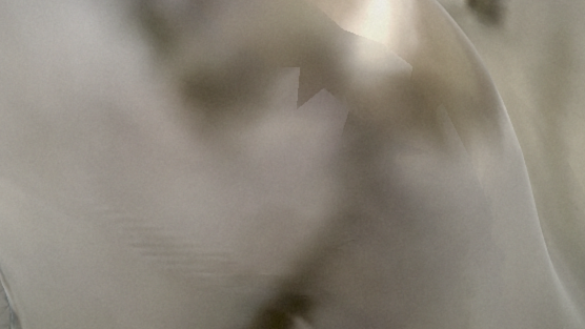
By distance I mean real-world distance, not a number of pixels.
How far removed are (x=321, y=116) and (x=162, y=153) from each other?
0.043 ft

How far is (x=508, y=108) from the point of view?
9.3 centimetres

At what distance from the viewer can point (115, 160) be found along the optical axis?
0.030m

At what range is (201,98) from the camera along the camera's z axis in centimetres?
2.7

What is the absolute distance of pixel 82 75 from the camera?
1.15 inches

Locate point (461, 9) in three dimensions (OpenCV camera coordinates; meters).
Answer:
(0.048, -0.044, 0.106)

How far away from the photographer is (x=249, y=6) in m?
0.026

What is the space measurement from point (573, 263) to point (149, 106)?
8.8 centimetres

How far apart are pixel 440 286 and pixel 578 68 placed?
0.104 meters

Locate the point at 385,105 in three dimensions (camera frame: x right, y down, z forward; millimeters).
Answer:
(7, -5, 29)

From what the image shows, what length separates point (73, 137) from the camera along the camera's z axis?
0.102ft

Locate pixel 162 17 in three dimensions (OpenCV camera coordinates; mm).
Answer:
(-10, -11, 27)

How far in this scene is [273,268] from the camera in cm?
3.3

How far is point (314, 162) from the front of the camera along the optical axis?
0.093 ft

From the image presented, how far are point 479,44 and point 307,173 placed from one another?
3.68 inches

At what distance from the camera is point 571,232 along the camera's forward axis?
84 millimetres

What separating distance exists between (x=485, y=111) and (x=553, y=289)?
0.071ft
